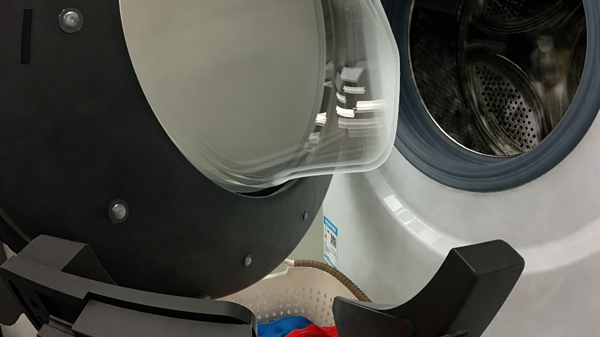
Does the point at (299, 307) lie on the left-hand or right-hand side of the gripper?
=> right
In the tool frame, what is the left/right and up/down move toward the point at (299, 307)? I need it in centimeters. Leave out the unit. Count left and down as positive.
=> [-4.1, 23.4]
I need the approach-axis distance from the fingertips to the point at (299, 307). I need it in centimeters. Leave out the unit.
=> 18.8
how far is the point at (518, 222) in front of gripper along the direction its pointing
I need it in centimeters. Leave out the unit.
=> 2.4
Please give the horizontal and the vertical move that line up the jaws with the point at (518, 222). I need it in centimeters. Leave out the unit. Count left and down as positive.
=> [-21.2, -2.4]
